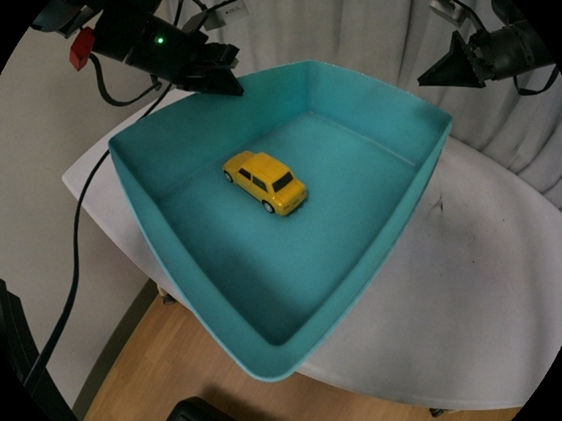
What distance is the yellow toy car at <273, 179> from the camera at?
Its depth is about 212 mm.
What distance is the turquoise storage box at <302, 254> from the camera at?
Its depth is about 203 mm.
What distance is the spot at <279, 15> from the camera at?
Its depth is about 344 mm.
